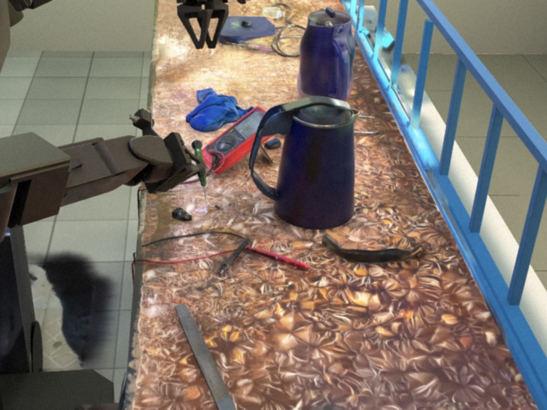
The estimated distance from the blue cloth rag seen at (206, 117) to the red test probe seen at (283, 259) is 0.57 m.
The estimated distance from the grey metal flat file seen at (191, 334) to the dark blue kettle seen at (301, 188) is 0.39 m.
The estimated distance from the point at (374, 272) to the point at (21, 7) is 0.79 m.
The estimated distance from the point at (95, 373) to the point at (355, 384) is 1.27 m.
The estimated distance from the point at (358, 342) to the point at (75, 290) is 1.93 m.
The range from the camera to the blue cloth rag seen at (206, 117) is 1.98 m.
